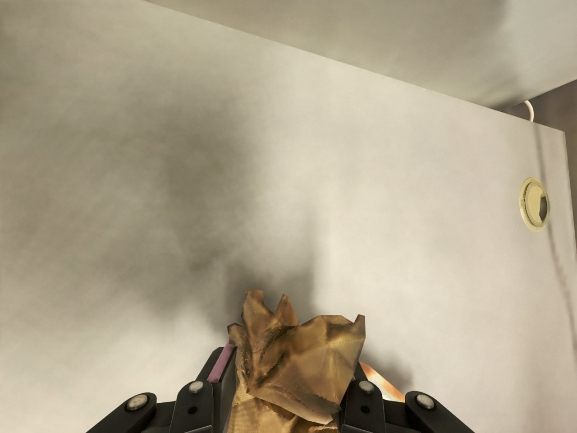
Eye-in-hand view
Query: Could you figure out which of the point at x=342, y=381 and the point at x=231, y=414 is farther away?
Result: the point at x=231, y=414
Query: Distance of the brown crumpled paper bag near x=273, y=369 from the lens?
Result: 10 cm
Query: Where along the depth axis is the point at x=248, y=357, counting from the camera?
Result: 11 cm
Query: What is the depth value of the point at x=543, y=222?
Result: 29 cm
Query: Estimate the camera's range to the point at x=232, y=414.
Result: 12 cm
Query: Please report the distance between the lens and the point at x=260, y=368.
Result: 10 cm
